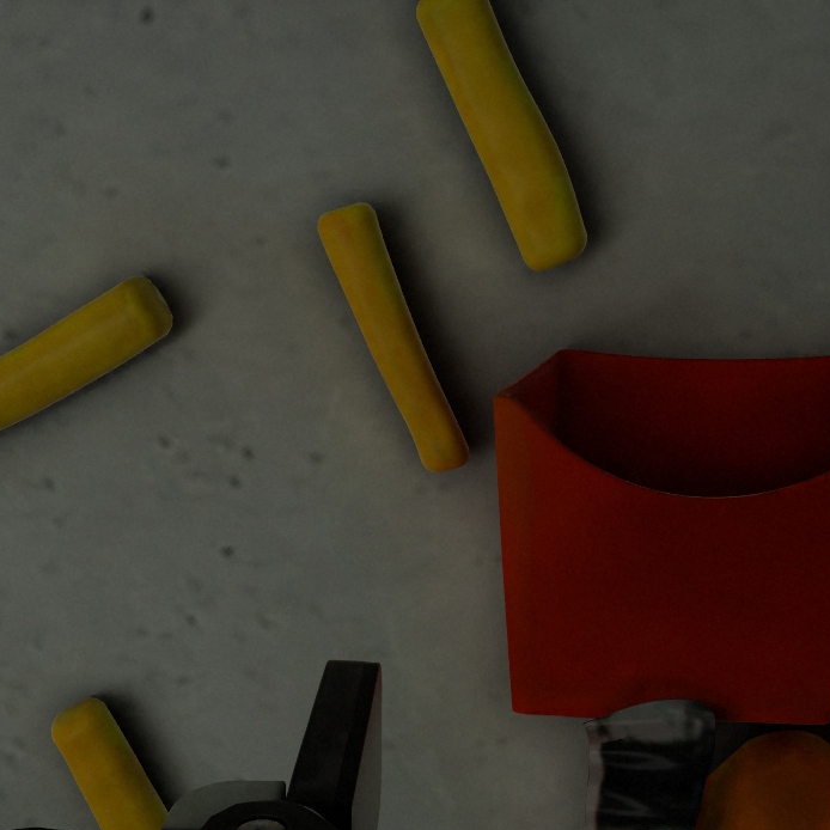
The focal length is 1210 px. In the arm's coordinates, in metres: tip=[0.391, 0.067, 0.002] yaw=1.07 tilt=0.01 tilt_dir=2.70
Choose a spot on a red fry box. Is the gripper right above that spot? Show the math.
Red fry box: pixel (767, 514)
Going straight down, the gripper lands at: (655, 573)
Error right in the image: about 0.018 m
Error up in the image: about 0.013 m
Image right, in the arm's axes = (cos(yaw), sin(yaw)) = (cos(1.07), sin(1.07)) = (0.480, 0.877)
Image up, in the arm's axes = (-sin(yaw), cos(yaw)) = (-0.877, 0.480)
Move = error right * image right + error up * image up = 0.018 * (0.480, 0.877) + 0.013 * (-0.877, 0.480) = (-0.003, 0.022) m
Goal = tip + move = (0.391, 0.067) + (-0.003, 0.022) = (0.388, 0.089) m
Distance to move = sqrt((-0.003)^2 + 0.022^2) = 0.022 m
Lined up (within 0.02 m)? 0.022 >= 0.02, so no
